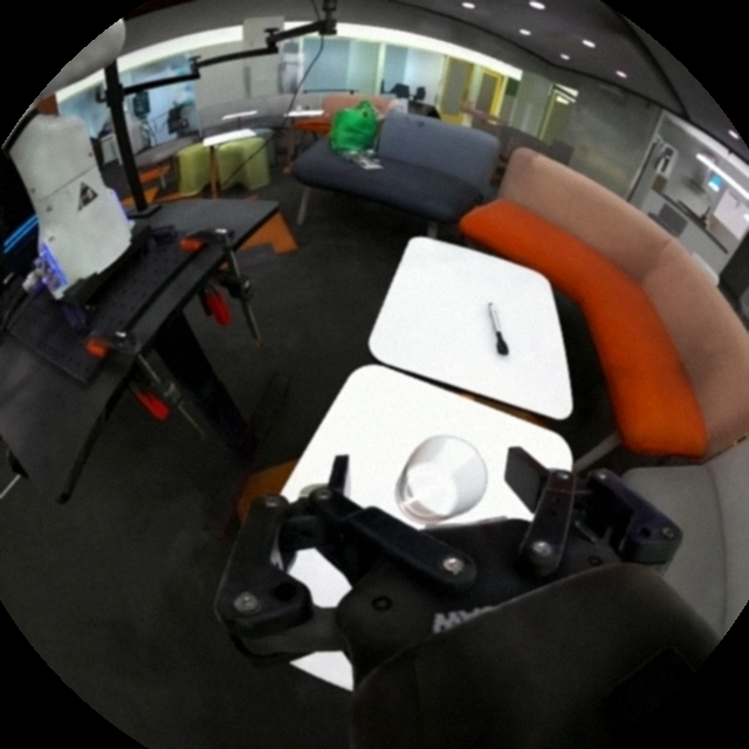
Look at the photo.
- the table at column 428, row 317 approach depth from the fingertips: 35.7cm
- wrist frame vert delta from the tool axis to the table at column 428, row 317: 8.9cm up
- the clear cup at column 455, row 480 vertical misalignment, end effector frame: 10.3cm down
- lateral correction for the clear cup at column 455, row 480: 7.0cm to the right
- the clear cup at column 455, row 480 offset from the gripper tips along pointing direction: 15.2cm
